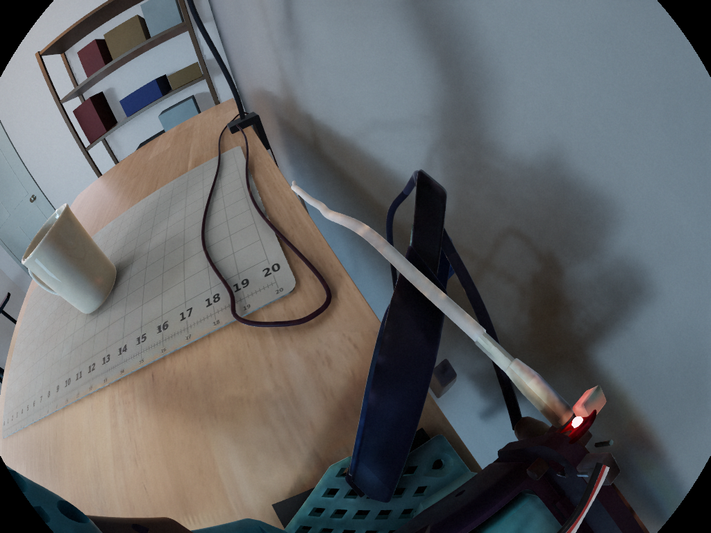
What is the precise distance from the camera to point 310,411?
0.130m

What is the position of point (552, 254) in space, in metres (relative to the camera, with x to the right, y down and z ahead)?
(0.128, -0.008, 0.149)

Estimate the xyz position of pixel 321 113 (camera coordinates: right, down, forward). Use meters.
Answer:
(-0.056, -0.256, 0.414)

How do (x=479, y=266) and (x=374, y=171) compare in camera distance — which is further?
(x=374, y=171)

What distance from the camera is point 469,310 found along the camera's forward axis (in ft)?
0.948

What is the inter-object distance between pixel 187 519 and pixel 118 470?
7.2cm

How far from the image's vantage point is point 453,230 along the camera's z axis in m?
0.250

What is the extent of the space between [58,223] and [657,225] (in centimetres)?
41.4

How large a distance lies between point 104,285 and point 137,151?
26.02 inches

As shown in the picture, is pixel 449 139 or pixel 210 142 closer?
pixel 449 139

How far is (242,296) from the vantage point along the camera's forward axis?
182 mm

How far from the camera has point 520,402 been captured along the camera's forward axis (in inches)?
9.94

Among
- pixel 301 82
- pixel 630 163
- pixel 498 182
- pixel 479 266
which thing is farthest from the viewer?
pixel 301 82

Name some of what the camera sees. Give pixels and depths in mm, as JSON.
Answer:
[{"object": "white cable", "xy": [397, 262], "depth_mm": 79}, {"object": "mug", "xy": [80, 283], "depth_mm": 175}]

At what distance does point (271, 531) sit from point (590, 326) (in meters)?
0.207

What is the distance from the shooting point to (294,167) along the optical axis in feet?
3.070

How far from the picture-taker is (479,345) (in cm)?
6.3

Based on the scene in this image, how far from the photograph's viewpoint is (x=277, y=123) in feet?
2.754
